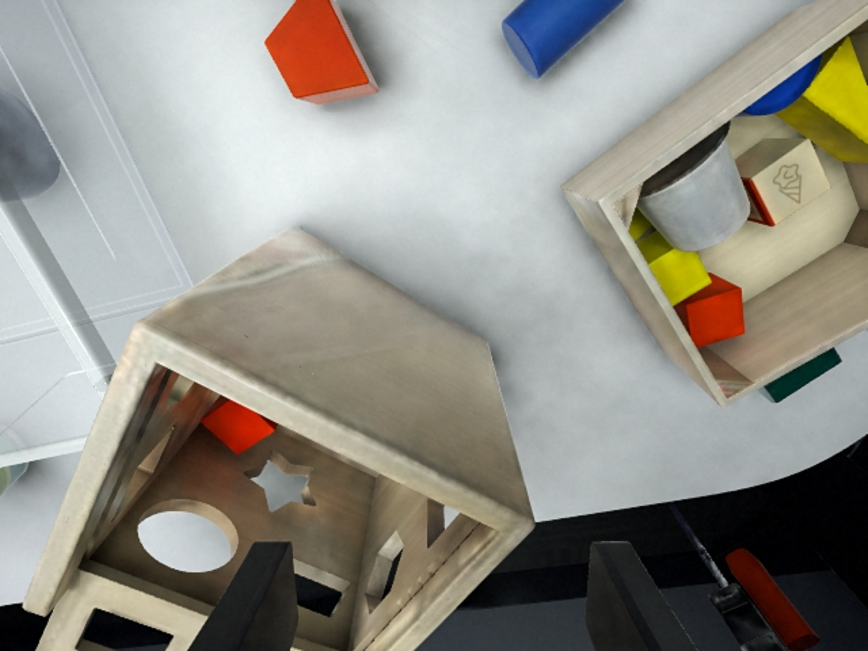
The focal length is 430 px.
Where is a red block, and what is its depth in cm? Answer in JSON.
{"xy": [308, 40], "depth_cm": 17.6}
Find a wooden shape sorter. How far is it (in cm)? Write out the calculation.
Location: (380, 421)
Endpoints: (88, 438), (512, 438)
Size in pixels = 512 − 88 = 424 px
Real size ≈ 14.6 cm
Distance = focal length × real size / size in pixels = 430 × 14.6 / 424 = 14.8 cm
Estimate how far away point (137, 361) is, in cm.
11.9
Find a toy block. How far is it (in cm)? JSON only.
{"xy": [781, 166], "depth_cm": 20.4}
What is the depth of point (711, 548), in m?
1.34
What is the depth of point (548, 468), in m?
0.32
